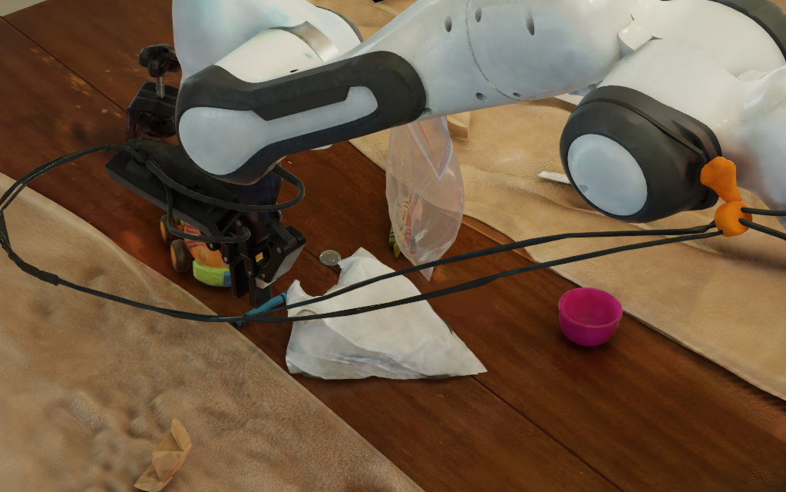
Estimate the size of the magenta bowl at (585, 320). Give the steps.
Physical span ≈ 5.6 cm
Edge pixels: (559, 310), (617, 325)
Span in pixels = √((617 − 559)² + (325 − 310)²) = 60 px
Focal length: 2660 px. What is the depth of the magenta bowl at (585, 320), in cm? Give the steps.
Distance = focal length × physical span ÷ span in pixels = 2660 × 5.6 ÷ 60 = 248.3 cm
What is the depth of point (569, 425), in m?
2.38
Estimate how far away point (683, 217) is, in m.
2.60
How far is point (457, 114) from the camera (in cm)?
270.7
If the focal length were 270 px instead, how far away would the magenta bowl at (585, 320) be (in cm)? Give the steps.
Distance = focal length × physical span ÷ span in pixels = 270 × 5.6 ÷ 60 = 25.2 cm
